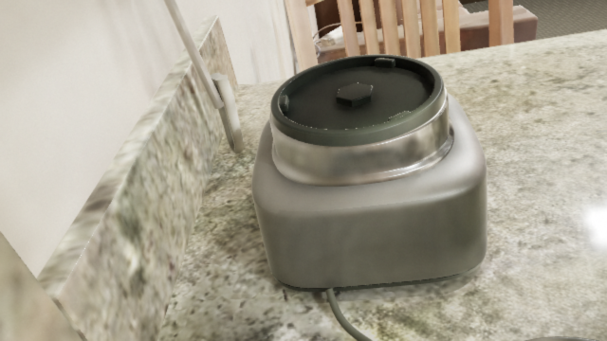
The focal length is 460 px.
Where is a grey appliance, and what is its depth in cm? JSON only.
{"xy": [395, 161], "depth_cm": 28.4}
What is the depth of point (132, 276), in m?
0.300
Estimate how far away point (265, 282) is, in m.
0.350
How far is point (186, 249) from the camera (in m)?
0.394
